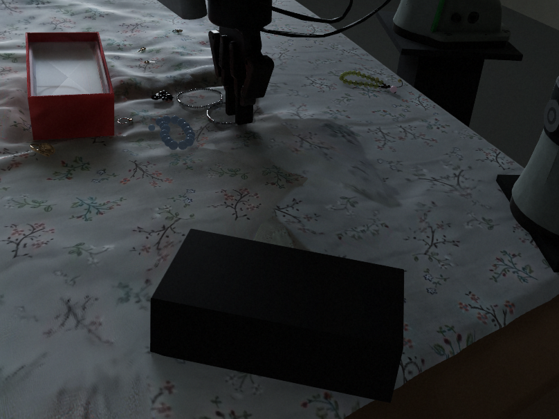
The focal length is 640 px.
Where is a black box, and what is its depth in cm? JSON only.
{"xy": [309, 321], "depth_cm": 46.5}
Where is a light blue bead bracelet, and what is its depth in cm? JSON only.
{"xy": [189, 133], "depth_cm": 78.0}
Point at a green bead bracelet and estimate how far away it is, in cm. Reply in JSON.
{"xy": [344, 81], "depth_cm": 97.1}
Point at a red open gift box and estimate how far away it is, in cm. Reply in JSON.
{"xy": [54, 74], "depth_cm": 81.5}
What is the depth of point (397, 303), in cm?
49.8
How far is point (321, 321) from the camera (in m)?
0.467
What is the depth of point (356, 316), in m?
0.477
